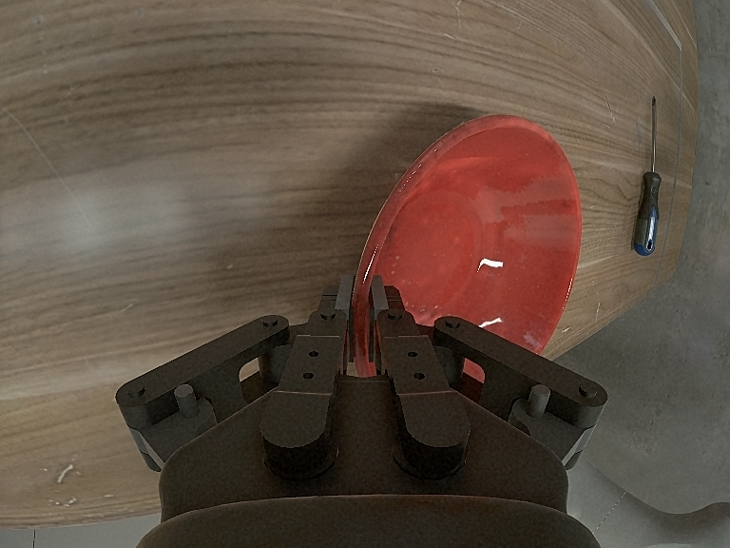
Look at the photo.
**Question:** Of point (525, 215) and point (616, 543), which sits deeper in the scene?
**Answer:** Point (616, 543)

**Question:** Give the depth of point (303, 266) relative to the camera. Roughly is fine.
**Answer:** About 17 centimeters

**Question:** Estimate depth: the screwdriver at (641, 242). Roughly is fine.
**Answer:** About 38 centimeters

